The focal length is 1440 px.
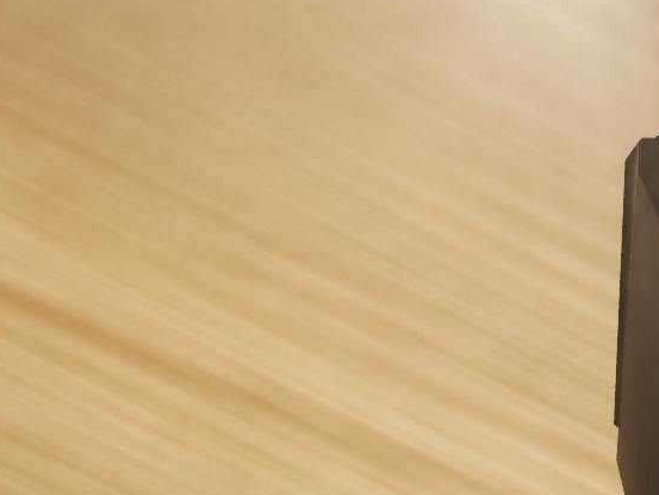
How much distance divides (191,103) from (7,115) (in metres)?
0.023

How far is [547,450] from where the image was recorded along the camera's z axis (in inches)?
7.73

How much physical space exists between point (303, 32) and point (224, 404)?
52 mm

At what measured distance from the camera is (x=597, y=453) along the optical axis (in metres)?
0.196

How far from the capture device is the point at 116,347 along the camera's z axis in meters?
0.191

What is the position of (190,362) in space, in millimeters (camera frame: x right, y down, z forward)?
(-18, 15, 192)

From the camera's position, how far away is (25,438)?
0.646 ft

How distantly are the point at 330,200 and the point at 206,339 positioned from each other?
1.00 inches

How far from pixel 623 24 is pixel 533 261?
33 millimetres

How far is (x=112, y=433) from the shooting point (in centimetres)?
19.6

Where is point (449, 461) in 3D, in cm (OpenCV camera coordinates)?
(1.6, 2.9, 19.7)

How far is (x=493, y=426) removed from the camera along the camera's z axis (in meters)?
0.195

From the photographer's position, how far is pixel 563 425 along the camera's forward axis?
195 mm

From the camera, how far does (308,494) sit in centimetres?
20.0

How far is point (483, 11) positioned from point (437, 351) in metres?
0.046

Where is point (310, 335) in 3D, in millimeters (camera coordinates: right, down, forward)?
(-2, 12, 190)

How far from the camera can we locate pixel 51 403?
195 millimetres

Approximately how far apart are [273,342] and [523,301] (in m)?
0.033
